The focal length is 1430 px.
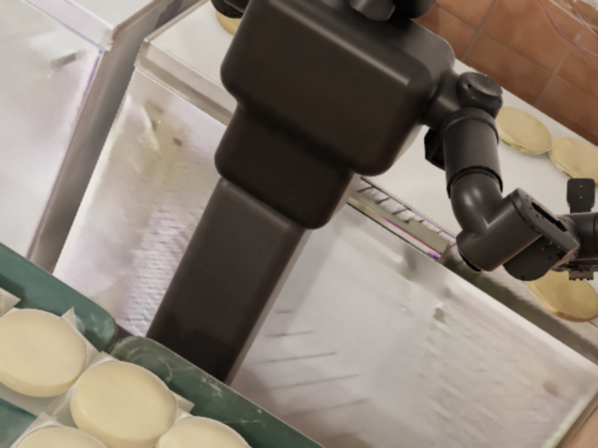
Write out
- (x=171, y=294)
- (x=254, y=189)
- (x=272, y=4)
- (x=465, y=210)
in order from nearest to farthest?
(x=465, y=210), (x=272, y=4), (x=254, y=189), (x=171, y=294)

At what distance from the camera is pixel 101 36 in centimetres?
278.0

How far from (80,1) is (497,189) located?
3.414ft

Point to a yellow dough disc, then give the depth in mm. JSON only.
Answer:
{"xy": [514, 127], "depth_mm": 3028}

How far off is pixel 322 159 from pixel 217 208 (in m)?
0.246

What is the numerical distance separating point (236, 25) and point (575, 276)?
88.8 cm

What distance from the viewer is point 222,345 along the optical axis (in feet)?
8.731

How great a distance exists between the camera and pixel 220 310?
103.36 inches

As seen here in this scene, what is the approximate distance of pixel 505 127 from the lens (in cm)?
301.5

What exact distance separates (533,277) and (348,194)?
0.454m

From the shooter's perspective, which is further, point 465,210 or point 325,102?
point 325,102

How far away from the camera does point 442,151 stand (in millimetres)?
2326

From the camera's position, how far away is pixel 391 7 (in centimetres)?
233.2

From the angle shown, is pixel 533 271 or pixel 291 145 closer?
pixel 533 271

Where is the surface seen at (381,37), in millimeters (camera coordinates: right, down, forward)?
(131, -296, 2276)

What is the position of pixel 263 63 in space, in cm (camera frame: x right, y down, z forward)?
(-5.7, -26.2, 233.0)

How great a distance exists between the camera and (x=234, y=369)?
274.6 cm

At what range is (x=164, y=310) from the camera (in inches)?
105.67
